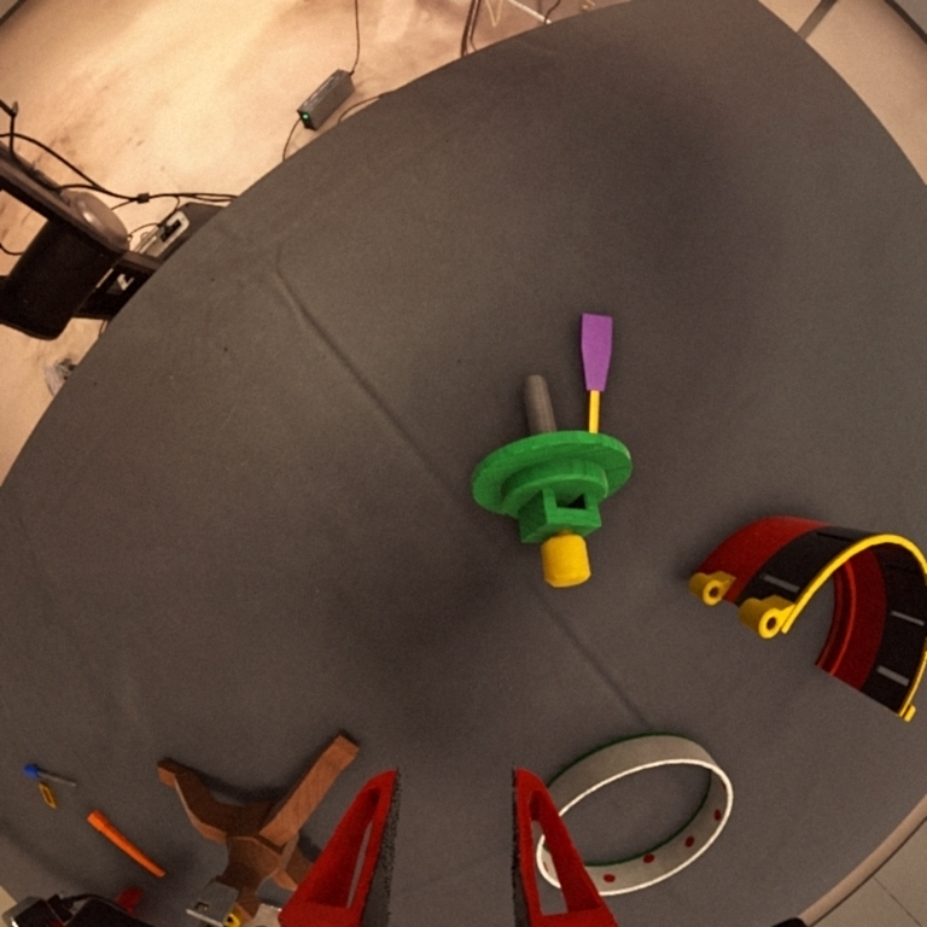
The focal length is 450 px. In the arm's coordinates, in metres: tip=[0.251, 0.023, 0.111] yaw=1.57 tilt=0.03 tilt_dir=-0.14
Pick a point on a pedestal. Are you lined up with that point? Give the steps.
Pedestal: at (229, 901)
Spot straight below the gripper: (459, 635)
Error right in the picture ≈ -0.114 m
Error up in the picture ≈ -0.127 m
Picture right, in the arm's axes = (cos(yaw), sin(yaw)) = (cos(1.57), sin(1.57)) = (0.001, 1.000)
Picture up, in the arm's axes = (-sin(yaw), cos(yaw)) = (-1.000, 0.001)
Move = error right * picture right + error up * picture up = -0.114 * (0.001, 1.000) + (-0.127) * (-1.000, 0.001) = (0.127, -0.114) m
New position = tip + move = (0.251, 0.023) + (0.127, -0.114) = (0.378, -0.091) m
Length of the move = sqrt(0.127^2 + (-0.114)^2) = 0.171 m
Lined up (within 0.02 m)? 0.171 >= 0.02, so no
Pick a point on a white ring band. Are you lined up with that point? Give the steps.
White ring band: at (583, 770)
Spot straight below the gripper: (459, 635)
Error right in the picture ≈ 0.071 m
Error up in the picture ≈ -0.086 m
Picture right, in the arm's axes = (cos(yaw), sin(yaw)) = (cos(1.57), sin(1.57)) = (0.001, 1.000)
Picture up, in the arm's axes = (-sin(yaw), cos(yaw)) = (-1.000, 0.001)
Move = error right * picture right + error up * picture up = 0.071 * (0.001, 1.000) + (-0.086) * (-1.000, 0.001) = (0.086, 0.071) m
New position = tip + move = (0.251, 0.023) + (0.086, 0.071) = (0.337, 0.094) m
Length of the move = sqrt(0.086^2 + 0.071^2) = 0.112 m
Lined up (within 0.02 m)? 0.112 >= 0.02, so no
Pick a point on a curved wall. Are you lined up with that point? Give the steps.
Curved wall: at (868, 624)
Spot straight below the gripper: (459, 635)
Error right in the picture ≈ 0.258 m
Error up in the picture ≈ -0.013 m (measured in the arm's xy plane; from this camera angle, the point appears above the landing spot)
Picture right, in the arm's axes = (cos(yaw), sin(yaw)) = (cos(1.57), sin(1.57)) = (0.001, 1.000)
Picture up, in the arm's axes = (-sin(yaw), cos(yaw)) = (-1.000, 0.001)
Move = error right * picture right + error up * picture up = 0.258 * (0.001, 1.000) + (-0.013) * (-1.000, 0.001) = (0.013, 0.258) m
New position = tip + move = (0.251, 0.023) + (0.013, 0.258) = (0.264, 0.281) m
Length of the move = sqrt(0.013^2 + 0.258^2) = 0.258 m
Lined up (within 0.02 m)? 0.258 >= 0.02, so no
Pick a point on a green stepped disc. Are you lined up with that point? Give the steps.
Green stepped disc: at (509, 483)
Spot straight below the gripper: (459, 635)
Error right in the picture ≈ 0.021 m
Error up in the picture ≈ 0.082 m
Picture right, in the arm's axes = (cos(yaw), sin(yaw)) = (cos(1.57), sin(1.57)) = (0.001, 1.000)
Picture up, in the arm's axes = (-sin(yaw), cos(yaw)) = (-1.000, 0.001)
Move = error right * picture right + error up * picture up = 0.021 * (0.001, 1.000) + 0.082 * (-1.000, 0.001) = (-0.082, 0.021) m
New position = tip + move = (0.251, 0.023) + (-0.082, 0.021) = (0.169, 0.044) m
Length of the move = sqrt((-0.082)^2 + 0.021^2) = 0.085 m
Lined up (within 0.02 m)? 0.085 >= 0.02, so no
